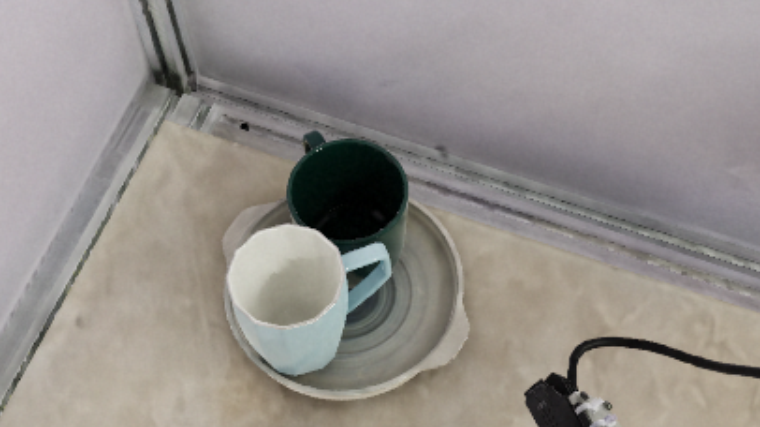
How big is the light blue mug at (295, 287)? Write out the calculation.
Physical span ≈ 9.9 cm
Edges: (254, 348), (329, 240)
Apparent span = sqrt((329 - 254)^2 + (348 - 240)^2) = 131 px
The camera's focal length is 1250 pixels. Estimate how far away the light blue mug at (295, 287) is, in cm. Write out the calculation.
Distance = focal length * physical span / apparent span = 1250 * 9.9 / 131 = 94.5 cm
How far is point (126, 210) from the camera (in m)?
1.039
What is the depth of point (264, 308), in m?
0.957
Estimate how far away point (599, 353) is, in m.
0.973
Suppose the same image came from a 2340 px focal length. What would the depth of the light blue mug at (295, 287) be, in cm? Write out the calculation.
Distance = focal length * physical span / apparent span = 2340 * 9.9 / 131 = 176.8 cm
